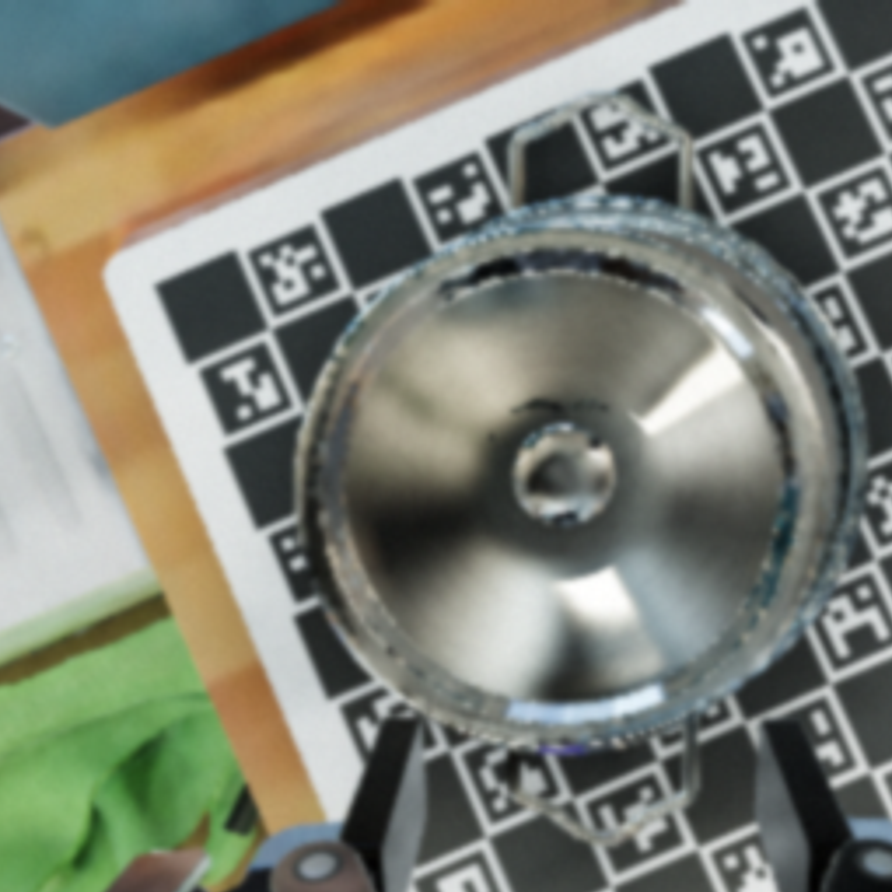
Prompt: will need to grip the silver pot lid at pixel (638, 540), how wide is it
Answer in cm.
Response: Approx. 9.7 cm

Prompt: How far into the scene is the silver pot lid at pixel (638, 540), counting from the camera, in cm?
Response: Approx. 17.6 cm

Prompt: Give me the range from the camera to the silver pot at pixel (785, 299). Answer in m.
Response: Approx. 0.184 m

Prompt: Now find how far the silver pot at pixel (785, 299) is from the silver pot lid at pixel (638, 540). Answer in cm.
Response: Approx. 5.4 cm

